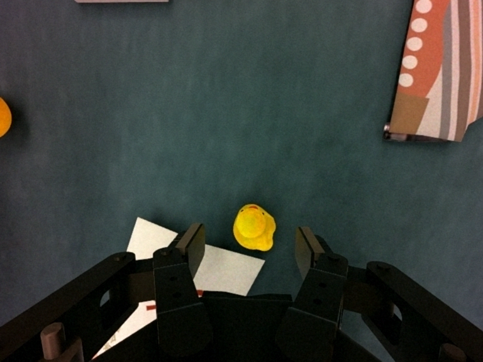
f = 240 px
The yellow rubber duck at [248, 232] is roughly 3.3cm across.
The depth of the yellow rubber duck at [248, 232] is 17.6cm.
